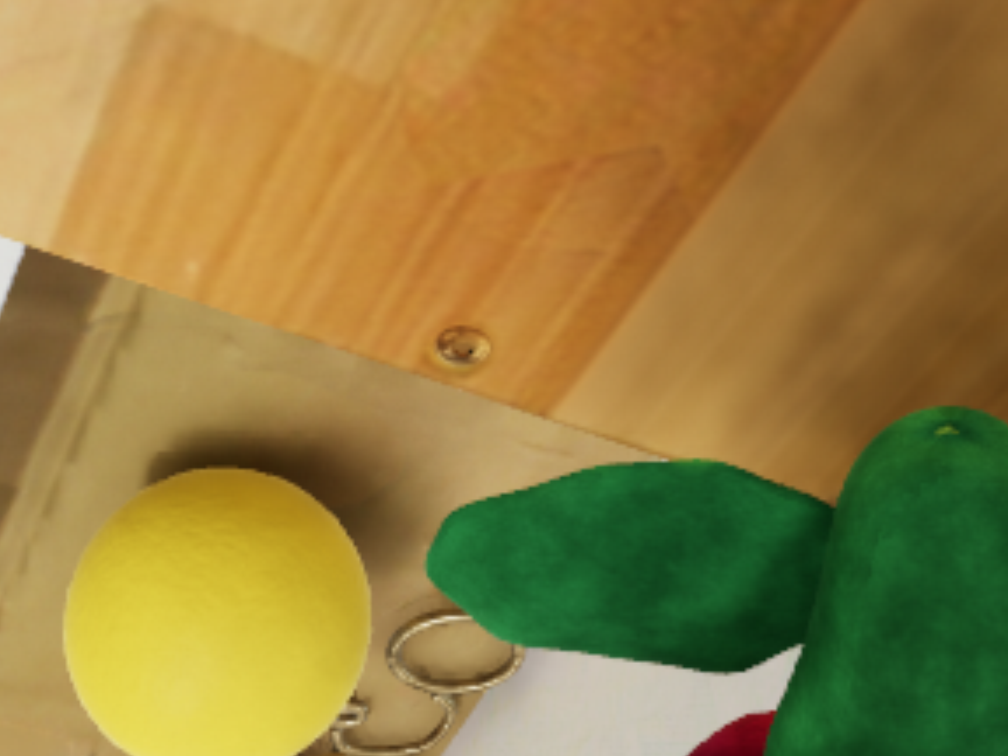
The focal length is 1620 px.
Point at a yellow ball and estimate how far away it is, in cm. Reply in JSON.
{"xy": [222, 565], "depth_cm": 30.7}
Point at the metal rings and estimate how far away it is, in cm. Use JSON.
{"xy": [488, 680], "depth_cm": 40.7}
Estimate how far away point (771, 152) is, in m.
0.166
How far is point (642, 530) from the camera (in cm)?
12.6
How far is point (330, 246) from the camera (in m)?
0.174
